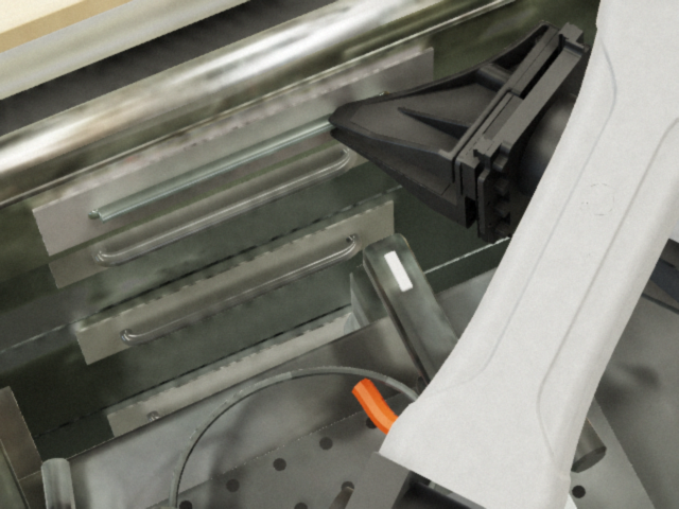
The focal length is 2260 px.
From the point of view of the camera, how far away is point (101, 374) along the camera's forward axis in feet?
4.924

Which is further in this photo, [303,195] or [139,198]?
[303,195]

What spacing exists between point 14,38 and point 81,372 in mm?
433

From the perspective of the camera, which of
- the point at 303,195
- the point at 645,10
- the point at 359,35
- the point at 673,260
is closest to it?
the point at 645,10

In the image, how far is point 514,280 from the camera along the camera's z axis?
2.630ft

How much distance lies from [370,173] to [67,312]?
0.206 meters

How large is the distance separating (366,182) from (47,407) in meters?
0.278

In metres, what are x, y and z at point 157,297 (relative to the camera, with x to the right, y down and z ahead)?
(-0.115, 0.027, 1.429)

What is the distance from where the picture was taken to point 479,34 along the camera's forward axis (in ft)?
3.821

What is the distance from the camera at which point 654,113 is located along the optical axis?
796mm

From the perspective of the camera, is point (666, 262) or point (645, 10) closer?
point (645, 10)

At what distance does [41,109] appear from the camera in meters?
1.211

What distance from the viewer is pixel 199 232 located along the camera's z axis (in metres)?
1.333

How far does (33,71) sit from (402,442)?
1.327ft

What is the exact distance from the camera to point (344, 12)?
3.601 ft

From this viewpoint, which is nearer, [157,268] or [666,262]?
[666,262]

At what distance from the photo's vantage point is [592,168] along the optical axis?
79.8 cm

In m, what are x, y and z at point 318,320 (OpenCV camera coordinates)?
(-0.015, 0.047, 1.581)

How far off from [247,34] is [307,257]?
0.274 meters

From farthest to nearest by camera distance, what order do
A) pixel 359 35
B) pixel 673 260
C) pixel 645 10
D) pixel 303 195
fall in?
pixel 303 195, pixel 359 35, pixel 673 260, pixel 645 10

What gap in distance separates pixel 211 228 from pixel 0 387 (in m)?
0.207

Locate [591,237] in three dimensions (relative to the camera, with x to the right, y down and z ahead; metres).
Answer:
(0.089, -0.006, 0.796)

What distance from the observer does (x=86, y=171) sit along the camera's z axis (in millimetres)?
1118
